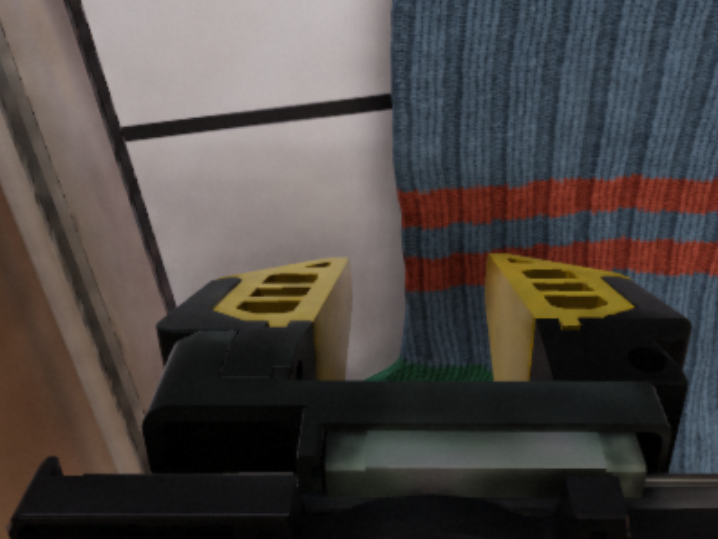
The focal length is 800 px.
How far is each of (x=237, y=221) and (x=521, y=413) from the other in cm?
12.0

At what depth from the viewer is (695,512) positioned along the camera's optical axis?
10.1 centimetres

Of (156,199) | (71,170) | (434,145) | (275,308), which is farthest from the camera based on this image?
(71,170)

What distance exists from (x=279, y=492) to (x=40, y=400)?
0.747ft

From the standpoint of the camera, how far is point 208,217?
0.688 ft

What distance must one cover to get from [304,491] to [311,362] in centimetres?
3.2

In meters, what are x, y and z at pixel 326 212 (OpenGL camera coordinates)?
(-0.008, 0.015, -0.207)

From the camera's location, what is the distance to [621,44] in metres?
0.170

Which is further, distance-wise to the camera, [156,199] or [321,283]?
[156,199]

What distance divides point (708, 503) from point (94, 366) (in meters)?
0.246

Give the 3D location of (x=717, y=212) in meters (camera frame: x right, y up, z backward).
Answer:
(0.088, 0.014, -0.192)

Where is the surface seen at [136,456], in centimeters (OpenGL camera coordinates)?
(-8.7, -7.3, -32.6)

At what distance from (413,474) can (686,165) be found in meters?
0.120

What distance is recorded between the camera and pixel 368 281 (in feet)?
0.715

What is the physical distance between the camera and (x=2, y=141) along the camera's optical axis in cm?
25.8

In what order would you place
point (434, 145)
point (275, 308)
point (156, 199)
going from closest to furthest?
point (275, 308)
point (434, 145)
point (156, 199)

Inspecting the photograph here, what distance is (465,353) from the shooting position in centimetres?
21.6

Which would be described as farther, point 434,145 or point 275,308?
point 434,145

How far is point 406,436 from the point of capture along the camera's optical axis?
0.106 metres

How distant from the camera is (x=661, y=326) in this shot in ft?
0.422

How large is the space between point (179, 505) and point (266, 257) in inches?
4.75

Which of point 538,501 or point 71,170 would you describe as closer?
point 538,501

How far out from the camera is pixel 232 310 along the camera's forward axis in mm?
144
